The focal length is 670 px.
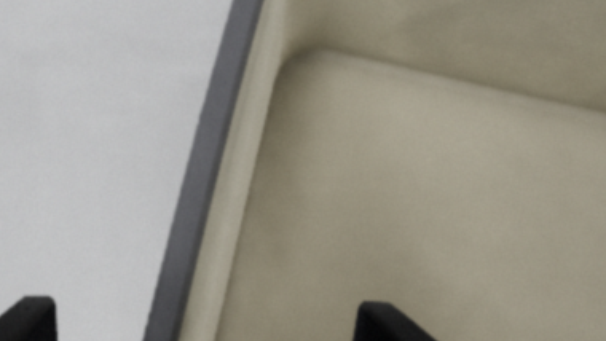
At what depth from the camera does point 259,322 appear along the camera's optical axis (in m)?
0.347

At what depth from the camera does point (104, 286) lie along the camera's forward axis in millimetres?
343

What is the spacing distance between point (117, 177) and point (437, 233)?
17.8cm

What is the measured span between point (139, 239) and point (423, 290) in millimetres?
153

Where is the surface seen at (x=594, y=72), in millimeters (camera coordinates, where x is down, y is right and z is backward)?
(-51, 150, -388)

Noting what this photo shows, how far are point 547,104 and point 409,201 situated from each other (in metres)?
0.104

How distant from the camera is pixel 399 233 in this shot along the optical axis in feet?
1.237

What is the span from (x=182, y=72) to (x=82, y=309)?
15.0 centimetres

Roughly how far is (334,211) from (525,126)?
0.407 ft

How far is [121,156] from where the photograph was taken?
14.56 inches

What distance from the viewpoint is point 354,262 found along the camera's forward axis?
367mm

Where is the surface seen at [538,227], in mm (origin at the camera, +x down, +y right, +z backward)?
(31, 125, -392)

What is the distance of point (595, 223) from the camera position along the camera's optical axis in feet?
1.307

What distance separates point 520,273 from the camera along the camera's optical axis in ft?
1.249

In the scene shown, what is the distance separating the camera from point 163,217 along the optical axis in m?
0.362

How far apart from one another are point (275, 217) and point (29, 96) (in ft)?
0.521

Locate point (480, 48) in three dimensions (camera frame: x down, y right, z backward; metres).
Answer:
(-0.065, 0.092, -0.384)

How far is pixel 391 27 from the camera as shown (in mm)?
379
